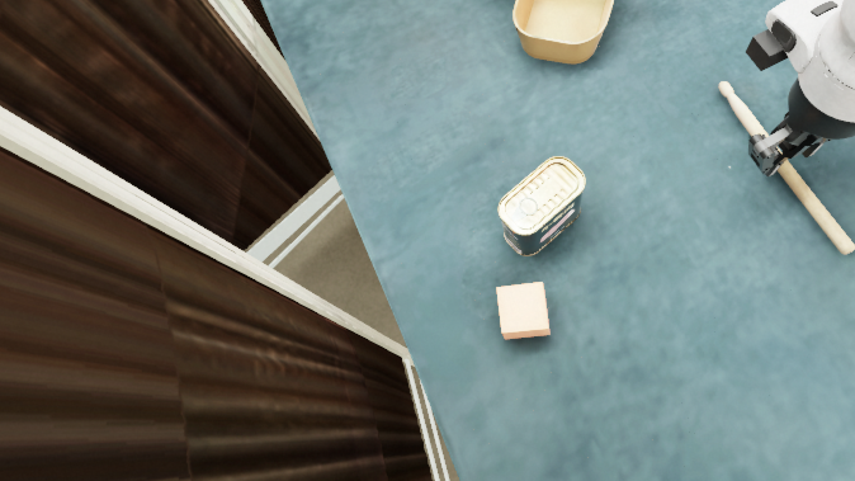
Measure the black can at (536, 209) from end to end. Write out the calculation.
Actual span ≈ 11.9 cm
Opposite edges: (504, 238), (582, 171)
Span in pixels = √((582 - 504)² + (238 - 171)²) = 103 px
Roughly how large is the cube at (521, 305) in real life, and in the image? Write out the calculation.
Actual span ≈ 5.9 cm
Opposite edges: (519, 284), (526, 337)
Span in pixels = √((526 - 519)² + (337 - 284)²) = 53 px
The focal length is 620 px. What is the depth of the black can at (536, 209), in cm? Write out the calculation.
Depth = focal length × actual span / span in pixels = 620 × 11.9 / 103 = 71.6 cm
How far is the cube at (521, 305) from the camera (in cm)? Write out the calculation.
Depth = focal length × actual span / span in pixels = 620 × 5.9 / 53 = 69.0 cm
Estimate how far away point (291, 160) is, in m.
1.24
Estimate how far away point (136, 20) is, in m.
0.79
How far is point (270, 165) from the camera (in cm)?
120.8
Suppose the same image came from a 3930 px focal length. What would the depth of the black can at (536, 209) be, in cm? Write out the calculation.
Depth = focal length × actual span / span in pixels = 3930 × 11.9 / 103 = 454.0 cm
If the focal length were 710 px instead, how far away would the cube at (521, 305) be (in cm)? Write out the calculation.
Depth = focal length × actual span / span in pixels = 710 × 5.9 / 53 = 79.0 cm
